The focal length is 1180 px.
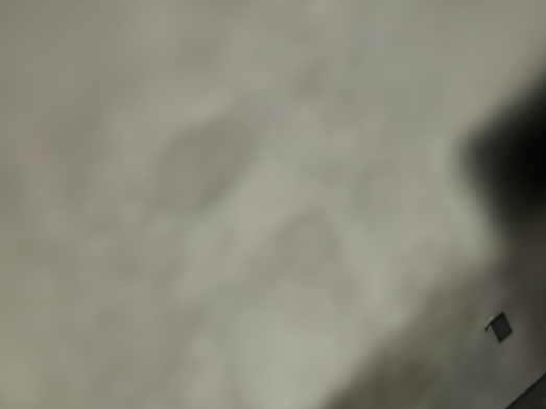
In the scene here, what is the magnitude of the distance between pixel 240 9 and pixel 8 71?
0.73m

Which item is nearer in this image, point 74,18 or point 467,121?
point 74,18

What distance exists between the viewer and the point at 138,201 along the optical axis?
11.833 ft

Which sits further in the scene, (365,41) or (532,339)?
(532,339)

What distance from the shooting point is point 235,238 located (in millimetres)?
3816

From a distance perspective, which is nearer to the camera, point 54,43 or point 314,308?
point 54,43

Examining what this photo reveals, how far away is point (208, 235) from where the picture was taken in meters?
3.76

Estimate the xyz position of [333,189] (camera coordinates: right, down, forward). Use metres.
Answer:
(0.202, -0.051, 3.942)

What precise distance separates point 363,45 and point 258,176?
0.55m

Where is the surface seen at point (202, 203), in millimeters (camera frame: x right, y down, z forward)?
(-223, -2, 3717)

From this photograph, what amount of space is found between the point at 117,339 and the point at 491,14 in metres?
1.67

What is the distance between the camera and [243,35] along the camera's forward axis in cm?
360.4

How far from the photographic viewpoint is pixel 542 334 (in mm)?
4641

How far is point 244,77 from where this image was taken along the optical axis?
3.65m

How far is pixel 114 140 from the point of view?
3505mm

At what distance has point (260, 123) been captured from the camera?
12.232 feet

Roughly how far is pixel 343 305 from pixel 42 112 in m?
1.32

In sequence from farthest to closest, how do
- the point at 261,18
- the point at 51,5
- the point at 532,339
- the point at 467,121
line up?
the point at 532,339 > the point at 467,121 > the point at 261,18 > the point at 51,5

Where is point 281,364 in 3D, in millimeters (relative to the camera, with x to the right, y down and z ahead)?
(29, 551, 4065)

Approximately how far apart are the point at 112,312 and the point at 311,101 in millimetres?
920

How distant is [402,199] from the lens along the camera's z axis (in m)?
4.10

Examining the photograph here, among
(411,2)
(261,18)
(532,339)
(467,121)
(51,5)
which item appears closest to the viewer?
(51,5)

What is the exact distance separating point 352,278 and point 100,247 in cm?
95.2
